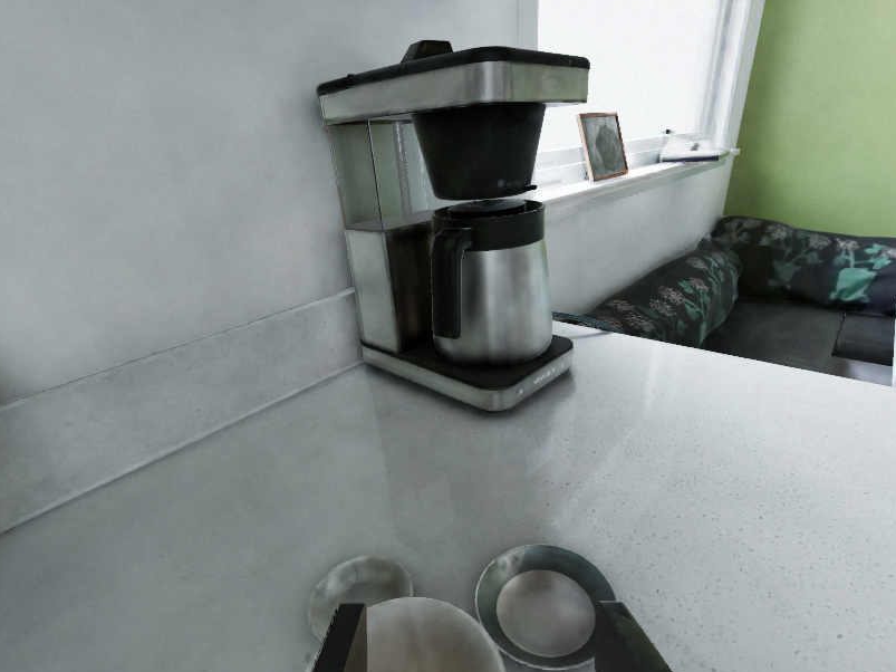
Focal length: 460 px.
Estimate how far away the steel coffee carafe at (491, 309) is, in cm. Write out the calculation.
Physical size ≈ 16.5 cm
Edge pixels: (485, 217), (495, 367)
Size in the image = √((495 - 485)² + (367 - 217)²) = 150 px
Distance = focal length × physical size / size in the image = 460 × 16.5 / 150 = 50.6 cm
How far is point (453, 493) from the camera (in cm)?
42.0
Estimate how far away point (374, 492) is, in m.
0.429
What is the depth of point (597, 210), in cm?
117.4
